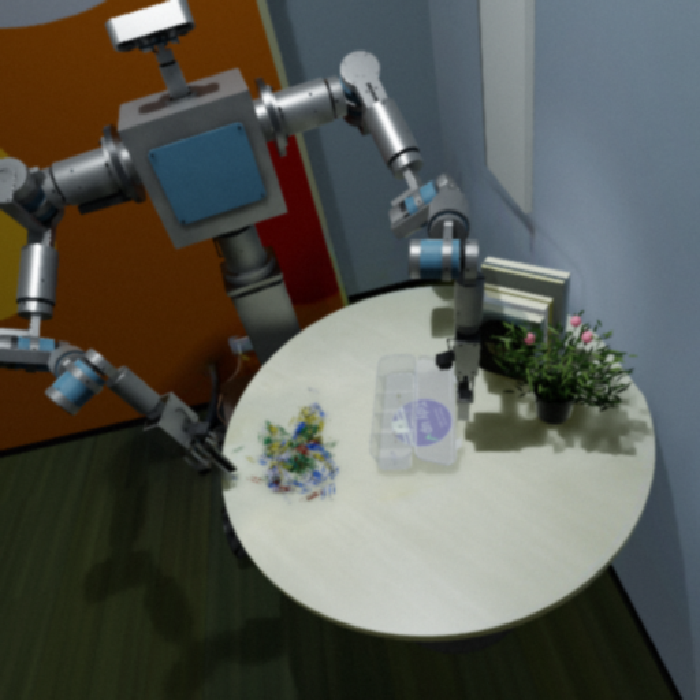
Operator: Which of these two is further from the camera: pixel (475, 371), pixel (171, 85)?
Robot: pixel (171, 85)
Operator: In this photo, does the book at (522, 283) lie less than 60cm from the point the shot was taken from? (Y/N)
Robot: N
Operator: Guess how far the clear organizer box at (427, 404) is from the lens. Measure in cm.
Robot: 118cm
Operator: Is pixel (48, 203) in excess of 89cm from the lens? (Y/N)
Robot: Y
